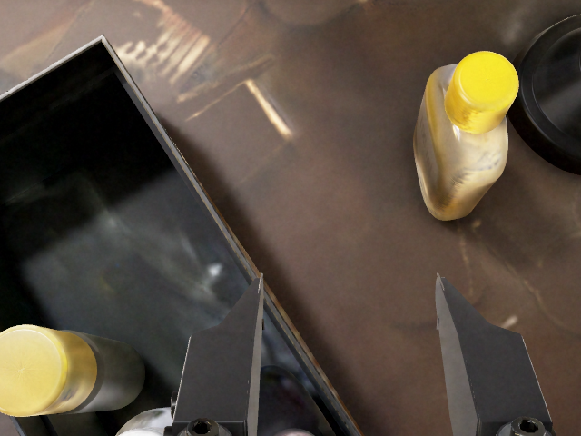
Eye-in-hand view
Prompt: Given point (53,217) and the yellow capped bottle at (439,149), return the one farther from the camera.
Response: Point (53,217)

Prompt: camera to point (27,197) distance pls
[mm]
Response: Around 415 millimeters

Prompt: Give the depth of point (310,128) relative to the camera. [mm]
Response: Around 419 millimeters

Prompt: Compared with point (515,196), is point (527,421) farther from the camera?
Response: Nope

